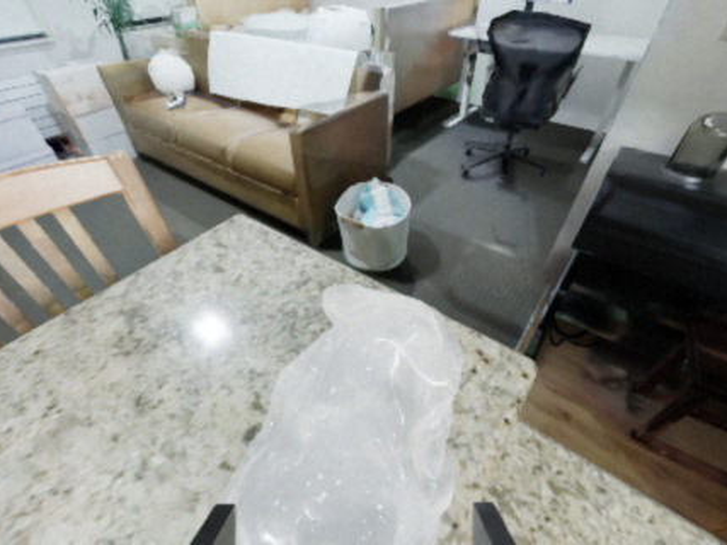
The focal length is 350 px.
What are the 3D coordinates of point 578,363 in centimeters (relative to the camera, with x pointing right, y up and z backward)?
(91.4, -38.7, -147.2)

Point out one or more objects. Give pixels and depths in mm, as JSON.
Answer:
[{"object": "wooden chair", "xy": [97, 174], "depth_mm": 547}, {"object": "waste bin", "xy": [366, 246], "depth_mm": 1724}]

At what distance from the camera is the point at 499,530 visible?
11.1cm

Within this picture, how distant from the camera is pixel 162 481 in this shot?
298 millimetres

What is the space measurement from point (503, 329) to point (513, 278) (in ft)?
1.207

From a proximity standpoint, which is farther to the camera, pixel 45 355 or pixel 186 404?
pixel 45 355

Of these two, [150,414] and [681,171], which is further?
[681,171]

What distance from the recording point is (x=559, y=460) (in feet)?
1.354

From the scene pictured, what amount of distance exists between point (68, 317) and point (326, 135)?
1.510 m

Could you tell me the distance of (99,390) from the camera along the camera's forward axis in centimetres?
35.9

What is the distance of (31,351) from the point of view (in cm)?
39.5

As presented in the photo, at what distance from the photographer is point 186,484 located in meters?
0.296

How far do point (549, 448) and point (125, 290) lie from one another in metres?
0.574

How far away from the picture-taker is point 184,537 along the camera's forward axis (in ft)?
0.885

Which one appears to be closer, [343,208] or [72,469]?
[72,469]

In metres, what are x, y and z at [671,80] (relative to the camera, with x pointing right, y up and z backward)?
(0.998, 0.619, -1.118)

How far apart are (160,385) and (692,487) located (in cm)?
161.4

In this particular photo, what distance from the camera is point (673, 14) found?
1.037 meters
